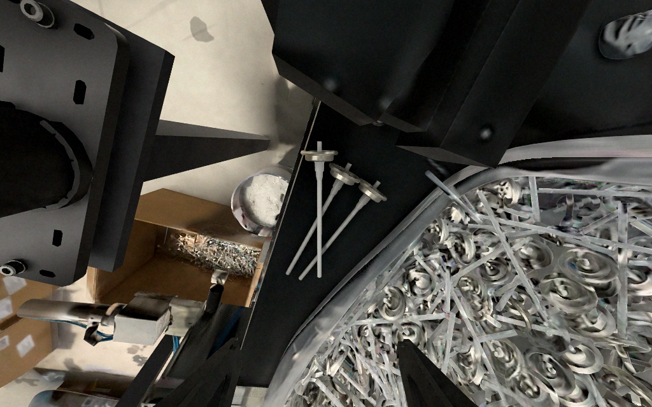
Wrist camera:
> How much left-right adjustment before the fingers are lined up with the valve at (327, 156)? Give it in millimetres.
Right 4 mm
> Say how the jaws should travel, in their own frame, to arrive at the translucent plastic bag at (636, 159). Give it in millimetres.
Right 223 mm, then up 89 mm, then forward 68 mm
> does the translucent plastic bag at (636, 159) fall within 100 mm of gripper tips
Nope
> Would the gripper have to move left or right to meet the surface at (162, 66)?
Left
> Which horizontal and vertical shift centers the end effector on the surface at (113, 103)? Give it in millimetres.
Left 140 mm, then up 125 mm
